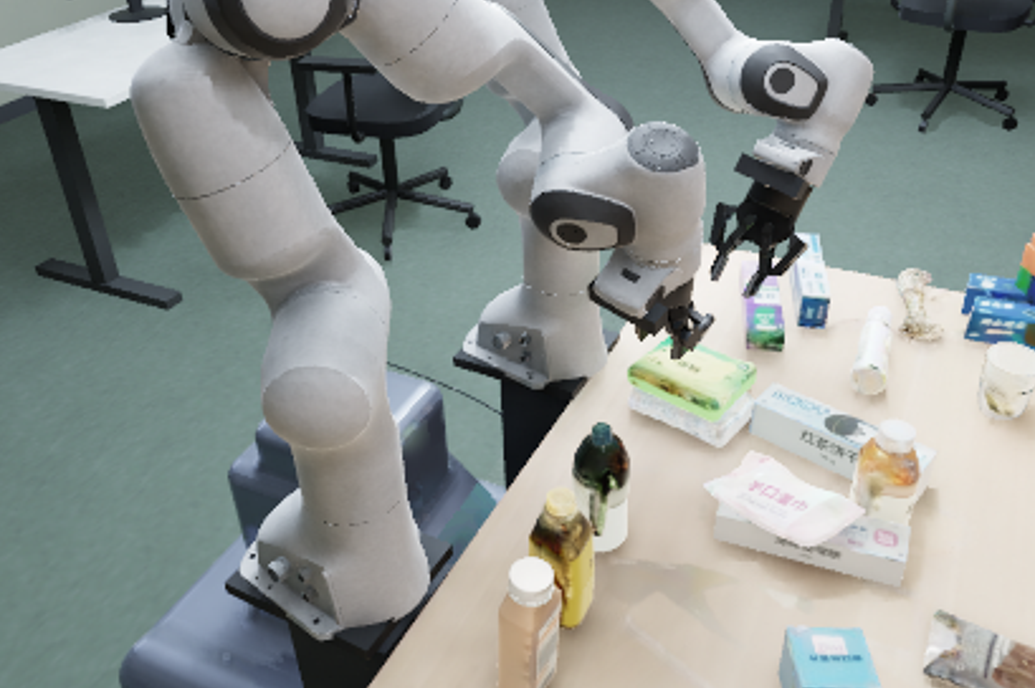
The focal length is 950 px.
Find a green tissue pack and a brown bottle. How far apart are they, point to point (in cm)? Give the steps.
Green tissue pack: at (709, 395), depth ≈ 124.0 cm
Brown bottle: at (522, 674), depth ≈ 91.9 cm
Gap across the image ≈ 35.0 cm
Depth gap = 124.0 − 91.9 = 32.1 cm
Total distance = √(gap across the image² + depth gap²) = √(35.0² + 32.1²) = 47.5 cm
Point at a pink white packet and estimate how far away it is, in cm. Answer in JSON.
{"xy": [808, 509], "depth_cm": 107.4}
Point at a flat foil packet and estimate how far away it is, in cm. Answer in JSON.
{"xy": [1010, 679], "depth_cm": 93.7}
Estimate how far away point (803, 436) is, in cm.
123.3
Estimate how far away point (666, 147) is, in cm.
91.8
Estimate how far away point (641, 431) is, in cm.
130.7
